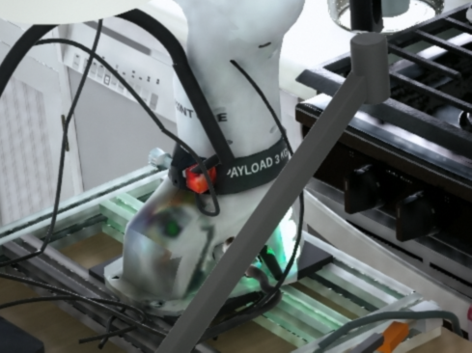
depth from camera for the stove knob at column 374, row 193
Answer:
I'd estimate 275 cm.
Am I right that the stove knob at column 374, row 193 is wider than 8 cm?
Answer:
nope
